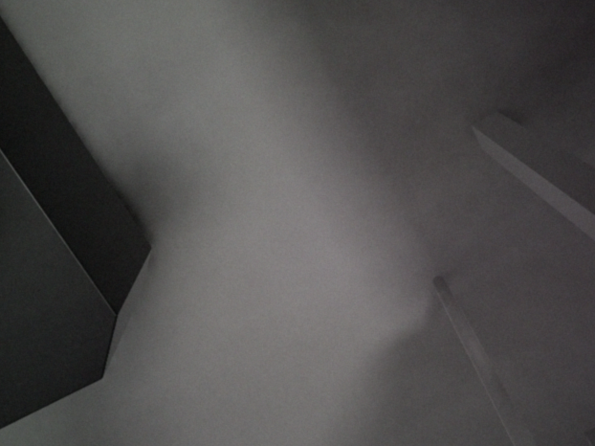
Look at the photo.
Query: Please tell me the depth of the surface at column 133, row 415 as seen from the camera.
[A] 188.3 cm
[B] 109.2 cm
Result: B
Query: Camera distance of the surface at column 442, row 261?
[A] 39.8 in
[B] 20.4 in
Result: A
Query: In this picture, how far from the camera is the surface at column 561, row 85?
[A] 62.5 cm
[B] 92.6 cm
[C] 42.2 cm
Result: B
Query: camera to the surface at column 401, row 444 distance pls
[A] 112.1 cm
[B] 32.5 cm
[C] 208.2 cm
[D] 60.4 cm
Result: A
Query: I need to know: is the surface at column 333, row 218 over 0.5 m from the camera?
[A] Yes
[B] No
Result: A
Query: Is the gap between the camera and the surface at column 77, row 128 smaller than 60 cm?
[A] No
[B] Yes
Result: A
